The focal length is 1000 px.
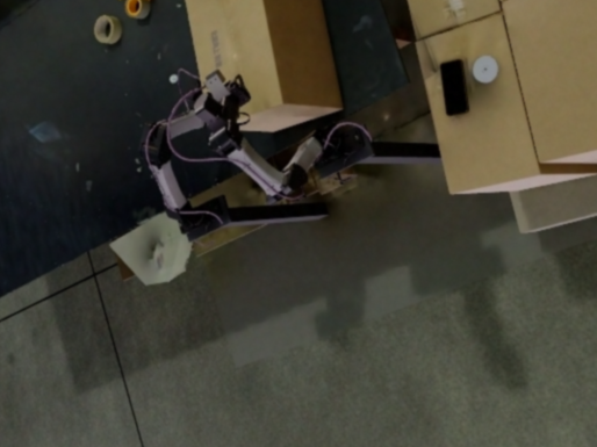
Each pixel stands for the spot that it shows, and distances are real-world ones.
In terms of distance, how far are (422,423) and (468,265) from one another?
65.7 cm

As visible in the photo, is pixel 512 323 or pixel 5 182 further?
pixel 5 182

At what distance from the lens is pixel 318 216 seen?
408.1 centimetres

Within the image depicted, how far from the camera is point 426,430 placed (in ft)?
12.839

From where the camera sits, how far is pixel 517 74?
2.923 m

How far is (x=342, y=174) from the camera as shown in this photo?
3.976 metres

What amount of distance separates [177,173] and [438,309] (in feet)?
3.714

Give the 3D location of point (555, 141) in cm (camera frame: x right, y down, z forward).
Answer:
(73.3, -23.5, 285.4)

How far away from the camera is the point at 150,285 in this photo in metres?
4.727

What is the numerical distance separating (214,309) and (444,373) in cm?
115.6

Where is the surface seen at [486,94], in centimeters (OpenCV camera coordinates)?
(56.0, -38.5, 297.7)

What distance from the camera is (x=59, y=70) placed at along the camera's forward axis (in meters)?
3.946

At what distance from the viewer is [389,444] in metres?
4.013

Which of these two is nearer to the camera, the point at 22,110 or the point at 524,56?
the point at 524,56

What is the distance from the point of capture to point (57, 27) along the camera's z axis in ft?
12.936

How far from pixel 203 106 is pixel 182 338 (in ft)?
6.967

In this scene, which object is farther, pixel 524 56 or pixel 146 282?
pixel 146 282
